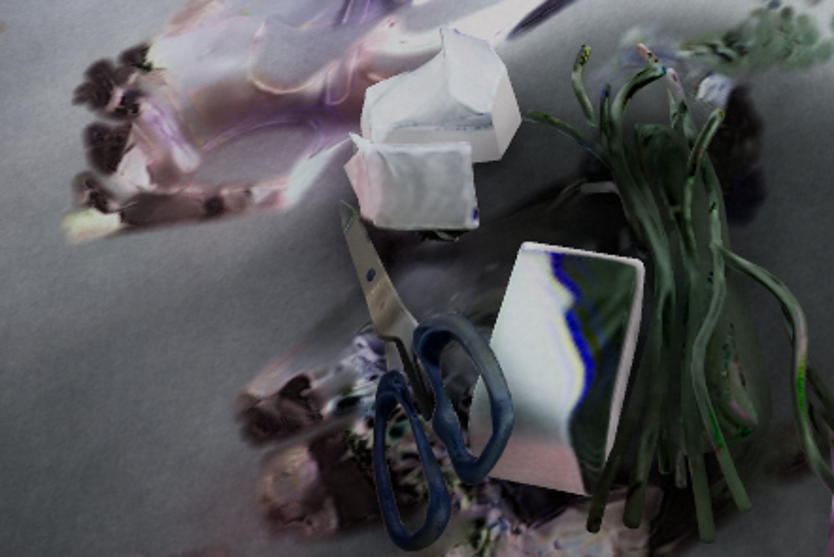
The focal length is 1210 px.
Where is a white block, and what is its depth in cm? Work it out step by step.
Location: (400, 182)
Opposite edges: (408, 229), (415, 143)
Apparent span = sqrt((415 - 408)^2 + (229 - 143)^2) = 86 px
Real span: about 3.7 cm
Depth = focal length * real span / apparent span = 1210 * 3.7 / 86 = 52.1 cm
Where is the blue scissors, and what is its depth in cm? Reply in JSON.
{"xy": [429, 335], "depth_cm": 47.8}
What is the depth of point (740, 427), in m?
0.46
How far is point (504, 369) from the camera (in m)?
0.45
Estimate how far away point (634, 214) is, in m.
0.53
